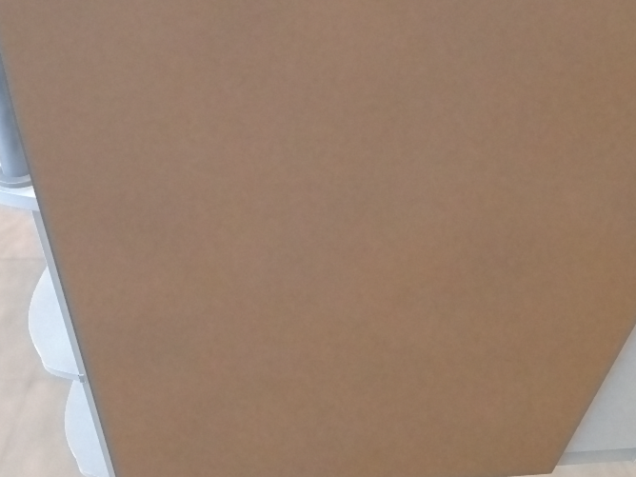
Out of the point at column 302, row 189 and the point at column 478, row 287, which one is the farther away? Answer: the point at column 478, row 287
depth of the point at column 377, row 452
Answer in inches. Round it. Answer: approximately 30 inches
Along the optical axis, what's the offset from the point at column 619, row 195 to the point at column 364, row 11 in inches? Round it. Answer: approximately -5 inches
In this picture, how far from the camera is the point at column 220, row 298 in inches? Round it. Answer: approximately 23 inches
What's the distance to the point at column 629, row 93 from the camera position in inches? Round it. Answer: approximately 19 inches
